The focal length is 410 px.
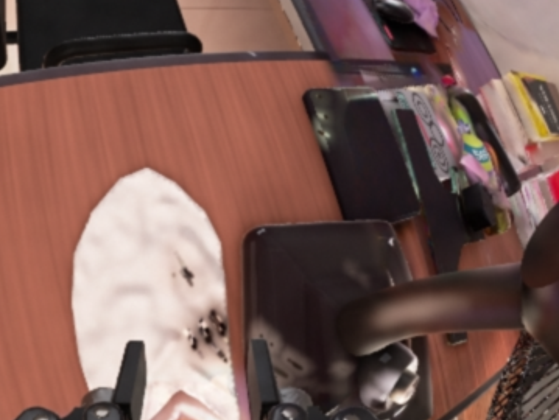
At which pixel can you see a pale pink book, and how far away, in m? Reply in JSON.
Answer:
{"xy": [528, 153], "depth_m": 0.834}

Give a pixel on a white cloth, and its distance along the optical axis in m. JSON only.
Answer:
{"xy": [133, 240], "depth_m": 0.487}

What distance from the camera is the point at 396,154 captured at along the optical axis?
70.3 cm

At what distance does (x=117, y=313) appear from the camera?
0.45m

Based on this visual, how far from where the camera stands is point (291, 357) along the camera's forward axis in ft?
1.63

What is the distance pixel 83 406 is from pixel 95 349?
0.36m

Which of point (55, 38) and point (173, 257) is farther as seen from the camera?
point (55, 38)

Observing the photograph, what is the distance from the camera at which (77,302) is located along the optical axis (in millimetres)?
436

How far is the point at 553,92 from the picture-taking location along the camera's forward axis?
0.93m

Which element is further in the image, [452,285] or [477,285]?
[452,285]

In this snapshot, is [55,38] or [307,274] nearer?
[307,274]

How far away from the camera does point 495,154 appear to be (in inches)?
31.56

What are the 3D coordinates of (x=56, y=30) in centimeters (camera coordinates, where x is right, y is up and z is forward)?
(-58.5, 49.1, 92.4)

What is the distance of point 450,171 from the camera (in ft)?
2.57

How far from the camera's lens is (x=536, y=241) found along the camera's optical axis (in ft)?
0.86

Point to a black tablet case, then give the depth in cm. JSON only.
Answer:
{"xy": [354, 156], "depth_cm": 66.9}

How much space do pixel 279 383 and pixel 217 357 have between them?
0.09 meters

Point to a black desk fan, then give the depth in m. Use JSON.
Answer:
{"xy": [360, 311], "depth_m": 0.456}

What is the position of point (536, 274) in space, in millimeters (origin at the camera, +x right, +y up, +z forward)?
(172, -43, 238)

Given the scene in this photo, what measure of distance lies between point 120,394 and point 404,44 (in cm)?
93.5

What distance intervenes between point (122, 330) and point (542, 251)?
1.419 ft
